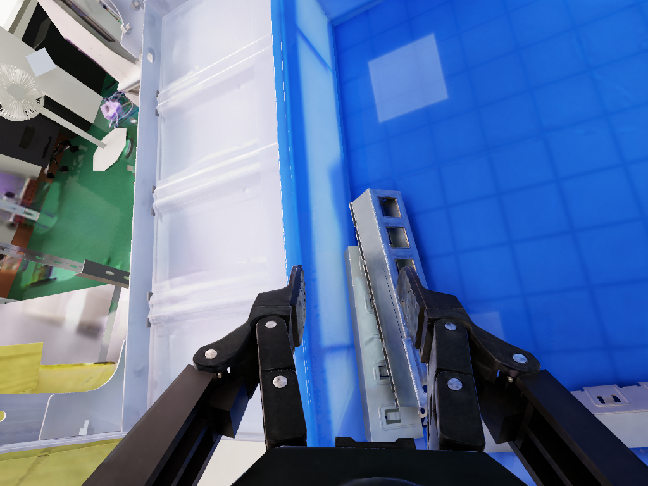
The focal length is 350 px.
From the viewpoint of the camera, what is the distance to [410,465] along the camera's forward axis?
0.069m

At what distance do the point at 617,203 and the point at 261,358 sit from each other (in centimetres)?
20.3

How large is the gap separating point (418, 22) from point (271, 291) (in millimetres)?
247

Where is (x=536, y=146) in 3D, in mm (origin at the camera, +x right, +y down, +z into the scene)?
(129, -58, 213)

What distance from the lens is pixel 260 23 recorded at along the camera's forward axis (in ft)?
1.172

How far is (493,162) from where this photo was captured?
0.730 feet

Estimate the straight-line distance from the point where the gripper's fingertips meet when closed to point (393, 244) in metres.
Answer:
0.075

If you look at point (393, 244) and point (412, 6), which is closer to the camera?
point (393, 244)

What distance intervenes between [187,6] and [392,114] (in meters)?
0.326

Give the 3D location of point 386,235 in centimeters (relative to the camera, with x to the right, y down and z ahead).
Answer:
(3.7, -0.5, 20.9)

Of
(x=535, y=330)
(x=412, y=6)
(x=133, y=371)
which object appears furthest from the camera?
(x=133, y=371)

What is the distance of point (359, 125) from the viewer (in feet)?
0.899

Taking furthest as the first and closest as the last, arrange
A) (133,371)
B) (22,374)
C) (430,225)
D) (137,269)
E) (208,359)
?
(22,374), (137,269), (133,371), (430,225), (208,359)

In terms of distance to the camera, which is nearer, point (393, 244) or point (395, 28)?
point (393, 244)

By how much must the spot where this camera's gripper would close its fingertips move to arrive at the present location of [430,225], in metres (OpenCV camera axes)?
(0.057, -0.028, 0.064)

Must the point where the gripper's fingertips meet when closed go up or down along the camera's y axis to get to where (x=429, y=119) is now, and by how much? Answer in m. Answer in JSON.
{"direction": "up", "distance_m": 0.104}

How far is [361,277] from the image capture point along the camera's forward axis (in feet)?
0.717

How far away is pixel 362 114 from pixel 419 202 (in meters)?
0.088

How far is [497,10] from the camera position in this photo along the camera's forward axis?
242mm

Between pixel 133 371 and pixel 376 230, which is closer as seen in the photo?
pixel 376 230

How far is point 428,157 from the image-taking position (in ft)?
0.797

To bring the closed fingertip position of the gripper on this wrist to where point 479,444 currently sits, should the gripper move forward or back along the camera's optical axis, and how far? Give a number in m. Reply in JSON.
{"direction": "back", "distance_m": 0.091}

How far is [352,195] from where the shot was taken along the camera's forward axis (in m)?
0.264

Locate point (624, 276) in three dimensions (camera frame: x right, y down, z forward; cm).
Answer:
(15.5, 1.7, 18.1)

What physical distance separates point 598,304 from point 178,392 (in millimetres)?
203

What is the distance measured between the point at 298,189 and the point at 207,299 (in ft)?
0.538

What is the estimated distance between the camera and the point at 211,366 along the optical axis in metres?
0.100
